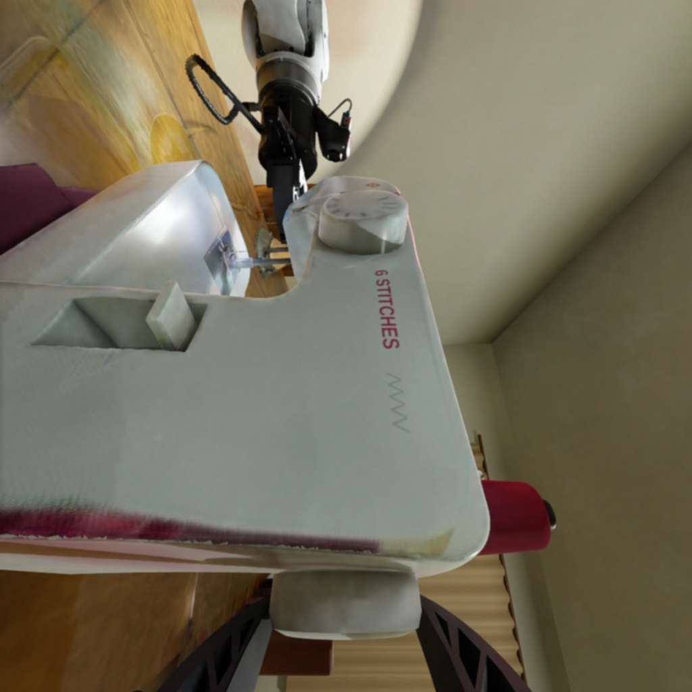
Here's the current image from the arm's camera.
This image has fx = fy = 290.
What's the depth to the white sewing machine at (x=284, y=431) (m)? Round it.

I'd say 0.10 metres.

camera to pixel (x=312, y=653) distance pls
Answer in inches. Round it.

Looks like 22 inches.

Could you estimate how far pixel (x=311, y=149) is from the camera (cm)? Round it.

The camera is 34 centimetres from pixel (x=311, y=149).

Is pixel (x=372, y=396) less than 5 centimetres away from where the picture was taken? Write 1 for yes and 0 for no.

0

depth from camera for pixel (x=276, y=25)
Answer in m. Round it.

The depth is 0.32 metres.

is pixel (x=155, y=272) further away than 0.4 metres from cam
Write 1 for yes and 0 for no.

0

